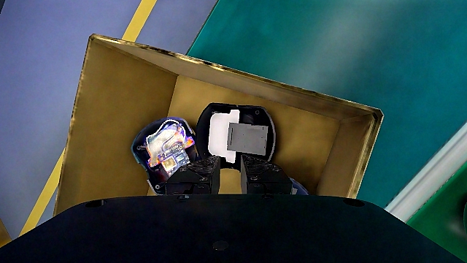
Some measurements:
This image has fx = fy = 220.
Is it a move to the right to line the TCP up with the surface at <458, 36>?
Yep

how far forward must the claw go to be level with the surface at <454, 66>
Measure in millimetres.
The surface at <454, 66> is 79 millimetres ahead.

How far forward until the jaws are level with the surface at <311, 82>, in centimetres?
Something like 12.7 centimetres.

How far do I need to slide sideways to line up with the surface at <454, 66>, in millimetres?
Around 262 millimetres to the right.

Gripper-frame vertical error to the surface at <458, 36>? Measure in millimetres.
Shift 138 millimetres up.

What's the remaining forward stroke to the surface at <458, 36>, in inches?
Roughly 3.2 inches.

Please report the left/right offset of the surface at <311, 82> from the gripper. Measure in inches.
About 4.4 inches to the right, I think.

